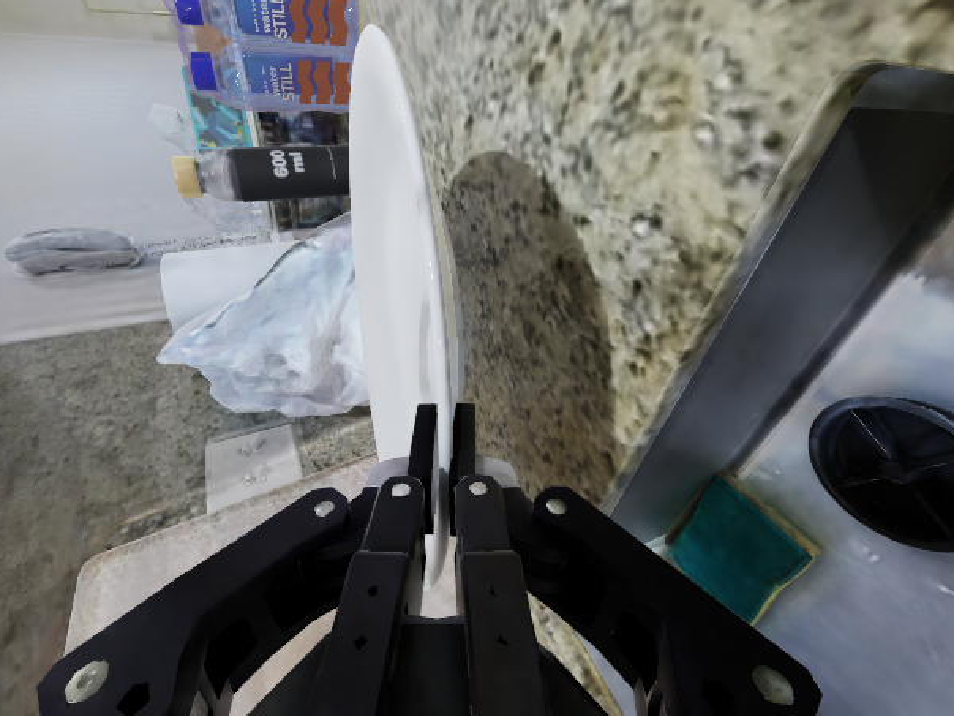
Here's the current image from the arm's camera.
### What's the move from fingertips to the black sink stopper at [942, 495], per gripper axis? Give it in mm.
Right 259 mm, down 78 mm, forward 46 mm.

